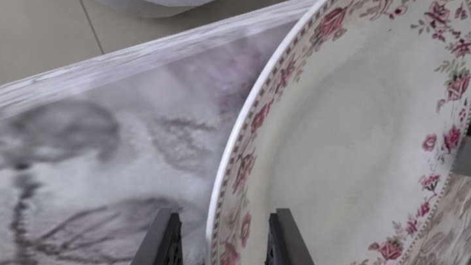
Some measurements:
Query: Which way should you move, and how far in each direction, so you point directly at the surface at x=136, y=178?
Result: 3.0 centimetres to the left and 1.6 centimetres up, roughly.
Query: From the tips of the fingers, how far forward along the approach axis is the surface at x=136, y=178?
Result: 1.1 centimetres or so.
Query: Which way to the surface at x=416, y=148 from the tool tip, left or right?
Result: Right, judging by the image.
